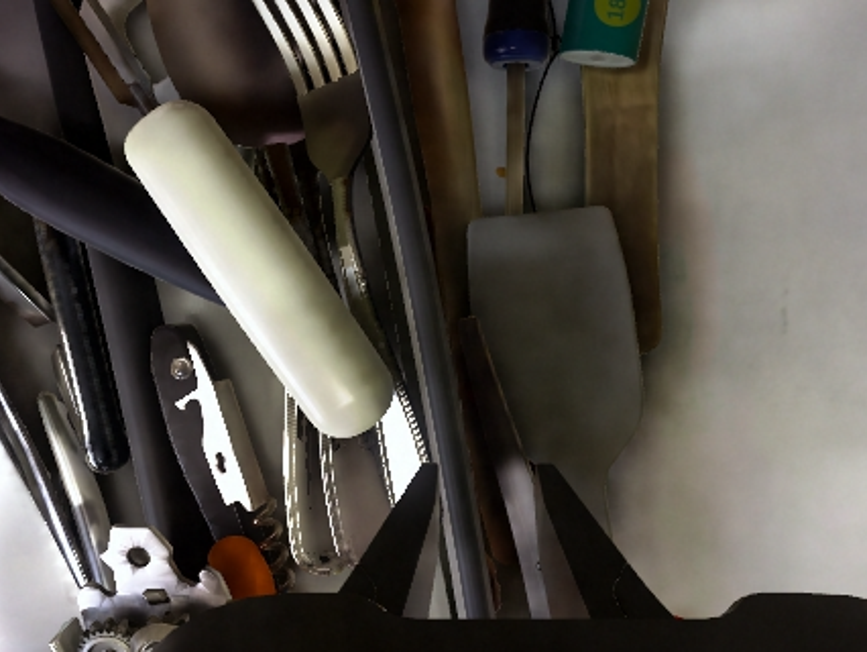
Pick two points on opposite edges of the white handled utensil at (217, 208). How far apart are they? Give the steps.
Physical span ≈ 2.7 cm
Edges: (179, 236), (258, 180)
Apparent span = √((258 − 179)² + (236 − 180)²) = 97 px
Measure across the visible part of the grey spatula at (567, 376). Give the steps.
Physical span ≈ 4.7 cm
Edges: (500, 385), (640, 367)
Apparent span = √((640 − 500)² + (385 − 367)²) = 141 px
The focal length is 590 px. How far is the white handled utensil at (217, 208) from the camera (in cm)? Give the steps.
Depth = focal length × physical span ÷ apparent span = 590 × 2.7 ÷ 97 = 16.4 cm
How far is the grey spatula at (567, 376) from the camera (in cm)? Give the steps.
Depth = focal length × physical span ÷ apparent span = 590 × 4.7 ÷ 141 = 19.7 cm
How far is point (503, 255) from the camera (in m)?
0.194
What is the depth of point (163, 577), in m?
0.184
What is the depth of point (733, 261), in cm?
20.5
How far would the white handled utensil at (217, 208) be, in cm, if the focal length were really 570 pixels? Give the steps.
Depth = focal length × physical span ÷ apparent span = 570 × 2.7 ÷ 97 = 15.9 cm
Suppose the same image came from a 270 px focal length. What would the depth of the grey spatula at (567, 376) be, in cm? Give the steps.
Depth = focal length × physical span ÷ apparent span = 270 × 4.7 ÷ 141 = 9.0 cm
